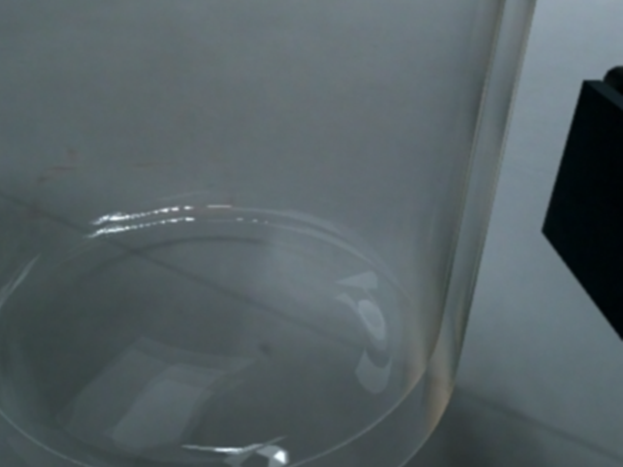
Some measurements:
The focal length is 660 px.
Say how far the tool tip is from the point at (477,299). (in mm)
59 mm
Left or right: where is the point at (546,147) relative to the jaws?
Right
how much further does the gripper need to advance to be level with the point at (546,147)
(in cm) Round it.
8 cm
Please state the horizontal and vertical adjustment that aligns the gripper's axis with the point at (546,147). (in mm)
Right by 80 mm; down by 38 mm
